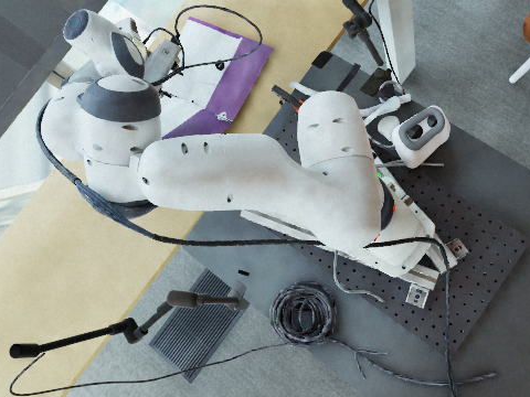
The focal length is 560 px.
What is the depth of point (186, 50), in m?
1.590
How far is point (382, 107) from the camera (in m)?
1.252
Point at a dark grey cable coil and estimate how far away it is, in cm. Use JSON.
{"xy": [327, 321], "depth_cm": 120.4}
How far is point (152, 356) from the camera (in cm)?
218.5
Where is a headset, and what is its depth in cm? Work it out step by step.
Location: (422, 132)
Opposite edges: (391, 149), (438, 107)
Size in pixels = √((438 − 391)² + (149 − 107)²) = 63 px
True size ≈ 13.7 cm
Distance = focal length × true size ÷ size in pixels = 560 × 13.7 ÷ 63 = 121.8 cm
